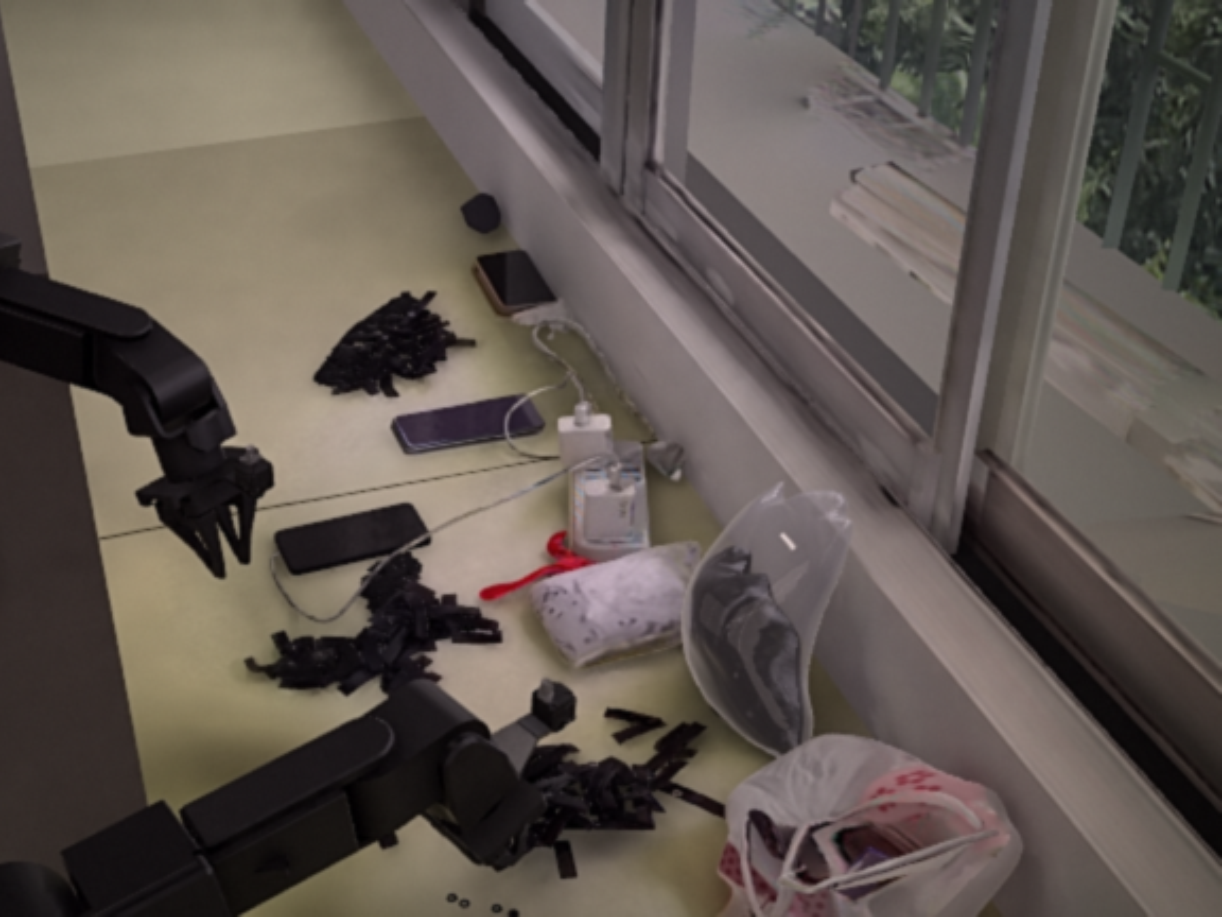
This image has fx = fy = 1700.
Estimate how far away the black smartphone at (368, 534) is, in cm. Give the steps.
Physical size ≈ 15.0 cm
Endpoints: (282, 554), (424, 522)
Size in the image = √((424 − 282)² + (554 − 522)²) = 146 px
Depth = focal length × physical size ÷ size in the image = 1700 × 15.0 ÷ 146 = 174.7 cm
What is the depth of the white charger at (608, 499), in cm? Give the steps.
Physical size ≈ 7.4 cm
Endpoints: (608, 466), (608, 538)
Size in the image = 538 − 466 = 72 px
Depth = focal length × physical size ÷ size in the image = 1700 × 7.4 ÷ 72 = 174.7 cm
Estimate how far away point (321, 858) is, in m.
1.149
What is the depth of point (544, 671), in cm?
155.2
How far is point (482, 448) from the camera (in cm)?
186.6
